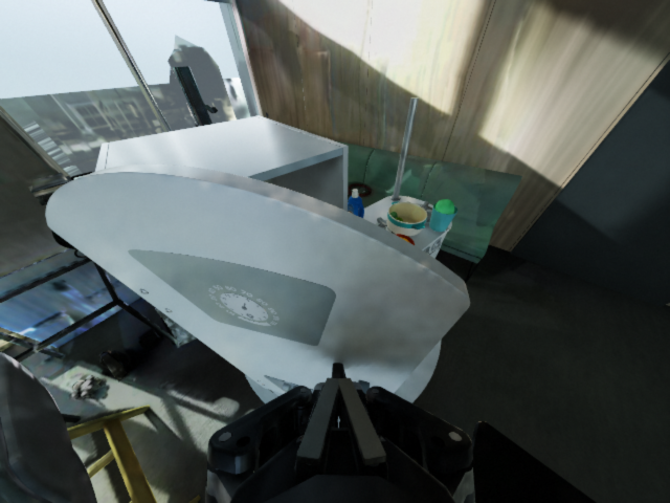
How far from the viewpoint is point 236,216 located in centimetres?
7.7

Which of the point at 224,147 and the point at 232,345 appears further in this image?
the point at 224,147

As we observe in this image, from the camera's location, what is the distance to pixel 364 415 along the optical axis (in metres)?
0.099

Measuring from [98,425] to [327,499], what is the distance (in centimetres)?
194.7

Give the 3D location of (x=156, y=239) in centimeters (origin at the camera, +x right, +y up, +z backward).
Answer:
(-9.5, 0.6, -10.5)

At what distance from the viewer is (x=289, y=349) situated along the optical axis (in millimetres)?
189

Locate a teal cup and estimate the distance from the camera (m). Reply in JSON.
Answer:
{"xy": [438, 222], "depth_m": 0.670}

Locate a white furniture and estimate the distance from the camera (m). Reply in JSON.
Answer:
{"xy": [381, 301], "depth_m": 0.094}

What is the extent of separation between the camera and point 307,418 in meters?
0.123

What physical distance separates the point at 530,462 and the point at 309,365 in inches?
28.73

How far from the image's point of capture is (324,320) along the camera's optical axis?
4.87 inches

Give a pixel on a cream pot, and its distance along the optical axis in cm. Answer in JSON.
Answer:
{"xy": [416, 213], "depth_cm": 69.4}

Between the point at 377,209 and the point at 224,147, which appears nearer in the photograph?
the point at 224,147

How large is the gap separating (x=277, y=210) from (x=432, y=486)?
4.68 inches

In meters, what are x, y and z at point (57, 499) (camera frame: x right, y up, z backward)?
(-0.776, -0.691, -0.548)

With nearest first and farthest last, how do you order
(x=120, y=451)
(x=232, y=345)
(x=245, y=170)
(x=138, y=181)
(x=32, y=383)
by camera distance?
(x=138, y=181) → (x=245, y=170) → (x=232, y=345) → (x=32, y=383) → (x=120, y=451)

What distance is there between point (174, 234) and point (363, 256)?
0.094 metres

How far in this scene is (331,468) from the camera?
81 millimetres

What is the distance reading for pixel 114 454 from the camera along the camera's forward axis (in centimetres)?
104.4

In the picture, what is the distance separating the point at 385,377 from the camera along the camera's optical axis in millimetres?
177
